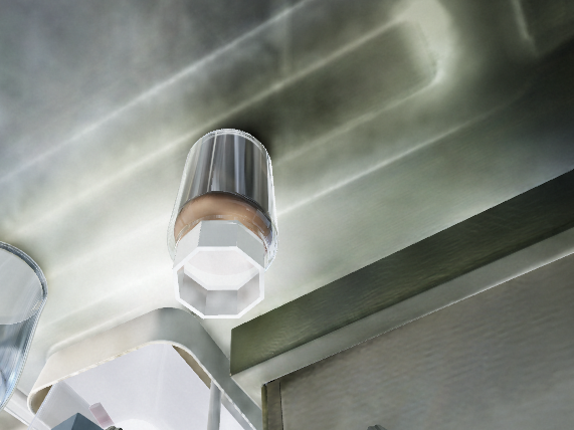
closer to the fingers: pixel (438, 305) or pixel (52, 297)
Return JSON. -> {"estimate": "pixel (438, 305)"}
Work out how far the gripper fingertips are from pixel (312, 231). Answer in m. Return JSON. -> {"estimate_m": 0.143}
